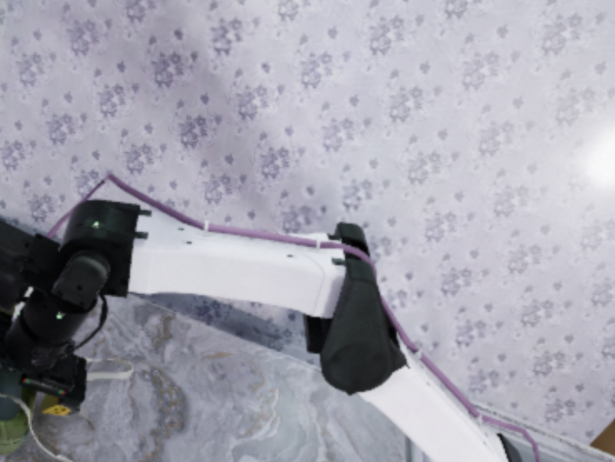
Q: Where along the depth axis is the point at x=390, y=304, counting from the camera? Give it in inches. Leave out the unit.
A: 45.2
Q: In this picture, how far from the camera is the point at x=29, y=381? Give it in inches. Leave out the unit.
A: 28.3
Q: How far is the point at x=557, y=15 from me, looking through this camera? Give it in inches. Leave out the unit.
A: 38.2
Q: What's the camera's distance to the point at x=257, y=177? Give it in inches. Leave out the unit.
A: 42.1
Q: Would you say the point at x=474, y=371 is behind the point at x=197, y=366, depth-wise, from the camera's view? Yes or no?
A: Yes.
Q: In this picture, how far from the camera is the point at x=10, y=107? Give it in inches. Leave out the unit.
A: 40.8
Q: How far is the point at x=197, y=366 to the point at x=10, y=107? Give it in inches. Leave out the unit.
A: 17.3
